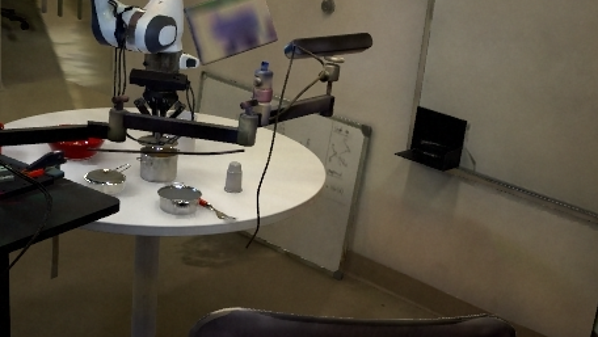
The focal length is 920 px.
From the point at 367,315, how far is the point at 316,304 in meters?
0.188

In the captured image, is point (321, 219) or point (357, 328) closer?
point (357, 328)

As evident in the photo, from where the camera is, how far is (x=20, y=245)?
161.1 centimetres

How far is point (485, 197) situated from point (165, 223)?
4.687 feet

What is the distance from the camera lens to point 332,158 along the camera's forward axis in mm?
3487

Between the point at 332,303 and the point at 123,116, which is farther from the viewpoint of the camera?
the point at 332,303

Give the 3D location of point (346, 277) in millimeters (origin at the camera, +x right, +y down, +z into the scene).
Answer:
(185, 421, 3548)

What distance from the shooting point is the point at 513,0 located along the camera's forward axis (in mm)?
2895

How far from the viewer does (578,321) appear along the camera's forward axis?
9.692 feet

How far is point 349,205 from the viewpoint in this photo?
11.332 feet

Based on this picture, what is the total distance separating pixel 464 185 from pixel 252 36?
1727 mm

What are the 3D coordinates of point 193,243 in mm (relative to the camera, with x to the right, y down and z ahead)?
(-425, 301, 3711)

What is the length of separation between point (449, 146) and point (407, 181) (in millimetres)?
247

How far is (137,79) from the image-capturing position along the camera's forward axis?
211.8 cm

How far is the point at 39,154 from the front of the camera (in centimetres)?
235.1

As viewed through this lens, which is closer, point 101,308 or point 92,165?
point 92,165

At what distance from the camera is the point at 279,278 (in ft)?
11.420
